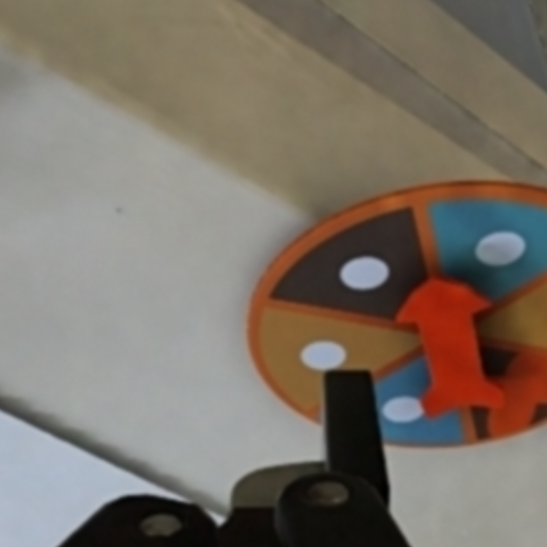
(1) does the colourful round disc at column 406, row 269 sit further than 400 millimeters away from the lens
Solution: No.
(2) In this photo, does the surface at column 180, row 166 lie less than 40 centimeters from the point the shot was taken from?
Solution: Yes.
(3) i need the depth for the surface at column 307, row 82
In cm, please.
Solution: 26.2 centimeters.
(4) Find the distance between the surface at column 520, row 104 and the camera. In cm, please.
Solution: 37.9 centimeters.
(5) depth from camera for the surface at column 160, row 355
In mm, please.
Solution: 266 millimeters.
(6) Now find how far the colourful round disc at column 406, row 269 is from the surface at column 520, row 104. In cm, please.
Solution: 16.3 centimeters.
